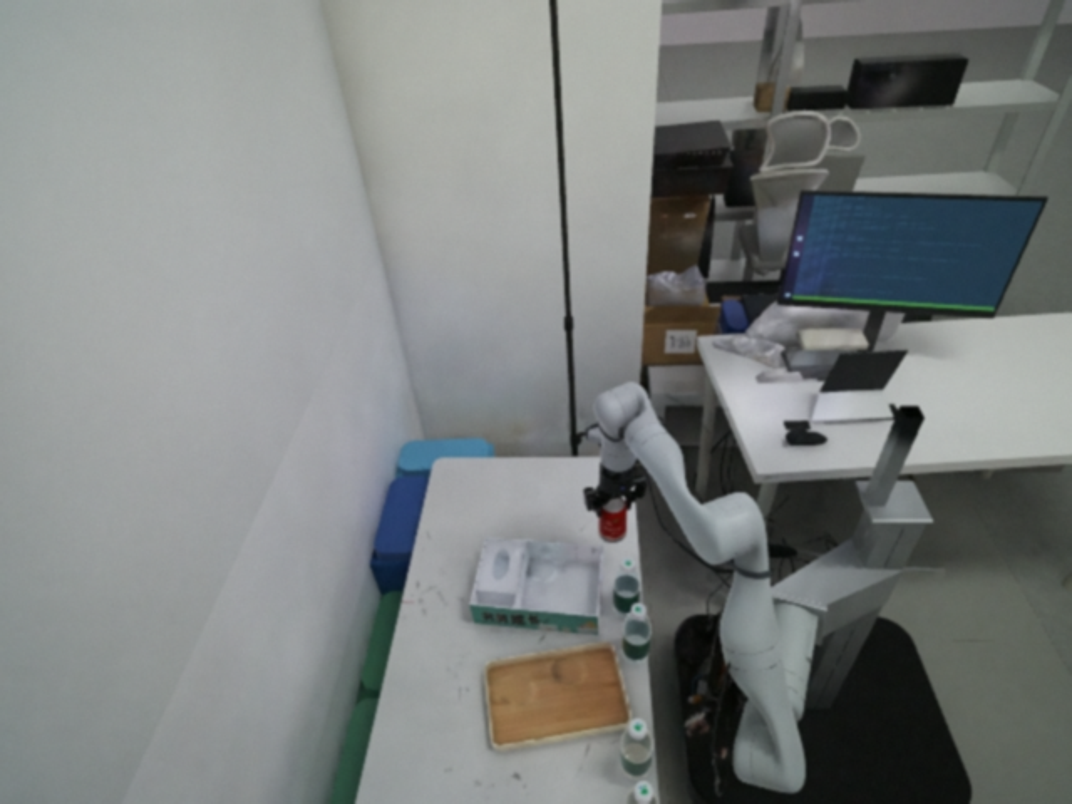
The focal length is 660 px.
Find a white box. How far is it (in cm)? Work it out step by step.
Pixel: (533, 590)
Endpoints: (475, 580), (601, 590)
Span in pixels = √((601 - 475)² + (590 - 580)²) = 126 px
Actual span ≈ 31.0 cm
Depth = focal length × actual span / span in pixels = 660 × 31.0 / 126 = 162.4 cm
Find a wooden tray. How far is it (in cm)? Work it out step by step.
Pixel: (528, 704)
Endpoints: (487, 707), (624, 684)
Span in pixels = √((624 - 487)² + (707 - 684)²) = 139 px
Actual span ≈ 30.2 cm
Depth = focal length × actual span / span in pixels = 660 × 30.2 / 139 = 143.4 cm
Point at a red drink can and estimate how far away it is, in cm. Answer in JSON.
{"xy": [617, 523], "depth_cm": 151.6}
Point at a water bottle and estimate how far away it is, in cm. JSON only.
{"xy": [637, 762], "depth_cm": 122.7}
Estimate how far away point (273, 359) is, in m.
1.289
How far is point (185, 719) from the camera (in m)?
0.993
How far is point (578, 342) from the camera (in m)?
2.165
